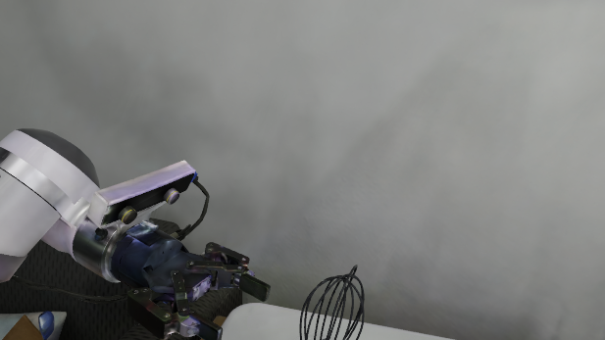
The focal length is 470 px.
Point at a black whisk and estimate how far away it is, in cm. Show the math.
Pixel: (358, 316)
Opposite edges: (300, 317), (364, 317)
Apparent size = 364 − 300 = 64 px
True size ≈ 6.0 cm
Distance from the camera = focal length × true size ÷ apparent size = 470 × 6.0 ÷ 64 = 44.1 cm
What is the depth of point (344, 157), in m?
0.904
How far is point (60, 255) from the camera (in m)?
0.925
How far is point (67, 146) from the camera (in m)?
0.506
